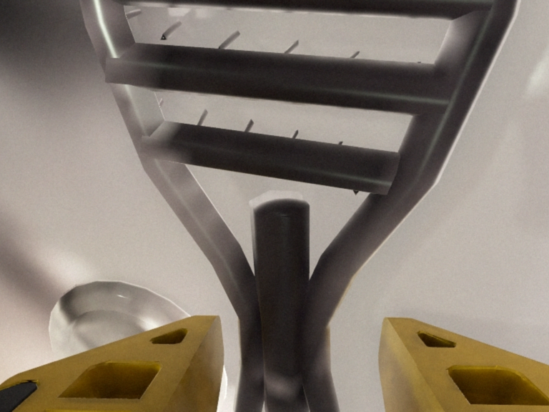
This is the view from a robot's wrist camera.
* **z offset point (68, 277) from point (307, 405):** 0.024 meters
* **z offset the black hairbrush located at (292, 329) from point (310, 78):** 0.021 meters
* **point (513, 277) z-depth:** 0.082 meters
* **viewer distance to point (282, 284):** 0.074 meters
* **estimated depth of point (545, 83):** 0.067 meters
* **point (304, 335) distance from lens:** 0.080 meters
